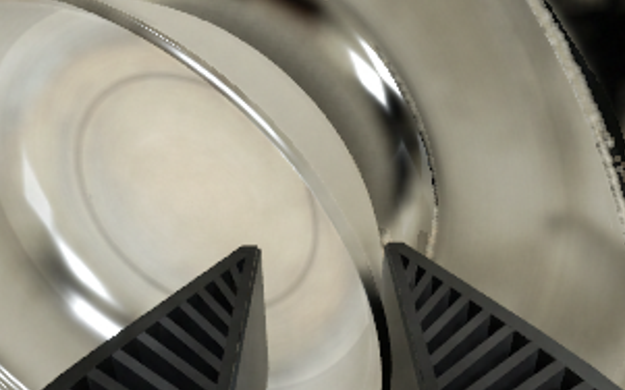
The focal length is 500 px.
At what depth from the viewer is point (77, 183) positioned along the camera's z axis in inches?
5.10

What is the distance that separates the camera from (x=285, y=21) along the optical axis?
0.299 ft

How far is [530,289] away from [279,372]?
2.57 inches

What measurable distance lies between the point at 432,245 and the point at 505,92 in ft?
0.13

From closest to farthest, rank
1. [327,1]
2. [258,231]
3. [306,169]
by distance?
[306,169] < [327,1] < [258,231]

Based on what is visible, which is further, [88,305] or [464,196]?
[88,305]

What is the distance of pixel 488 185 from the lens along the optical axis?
92 mm

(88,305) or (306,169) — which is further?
(88,305)

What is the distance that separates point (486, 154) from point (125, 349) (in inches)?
2.58

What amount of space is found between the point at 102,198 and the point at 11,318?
1.49 inches

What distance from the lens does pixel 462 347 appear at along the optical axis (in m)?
0.06

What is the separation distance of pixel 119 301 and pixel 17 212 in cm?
3.6

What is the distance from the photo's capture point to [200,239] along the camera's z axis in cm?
12.6

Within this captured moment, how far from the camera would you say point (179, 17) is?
0.250 ft

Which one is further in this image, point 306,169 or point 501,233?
point 501,233

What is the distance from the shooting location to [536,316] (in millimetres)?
94

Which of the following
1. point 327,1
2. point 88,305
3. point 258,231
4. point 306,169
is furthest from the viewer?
point 88,305

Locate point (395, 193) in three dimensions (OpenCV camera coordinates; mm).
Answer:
(17, 0, 101)

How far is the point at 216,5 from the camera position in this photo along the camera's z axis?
0.09 m

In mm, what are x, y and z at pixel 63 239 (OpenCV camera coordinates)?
(-68, 12, 138)

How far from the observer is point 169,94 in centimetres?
10.7

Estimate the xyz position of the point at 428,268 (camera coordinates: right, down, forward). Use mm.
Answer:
(17, 11, 74)

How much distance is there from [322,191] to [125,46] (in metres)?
0.07
